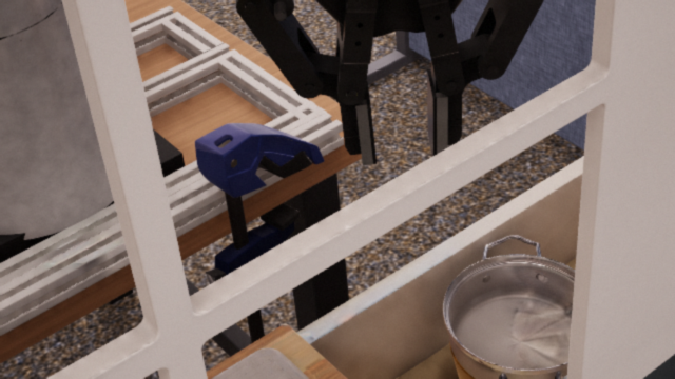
How far does the surface at [159, 190] lie from the point of view of this shot?
About 8.0 inches.

Looking at this photo, what's the depth of the surface at [289, 18]?
About 19.6 inches.

If I'm looking through this camera, how far away is the surface at [451, 174]?
About 10.1 inches.

For the surface at [335, 285] and the surface at [174, 290], whose distance to the camera is larger?
The surface at [335, 285].

Need depth of the surface at [544, 8] from the camera.
About 60.6 inches.

distance from the surface at [544, 8] to the surface at [159, 190]?
About 54.8 inches.

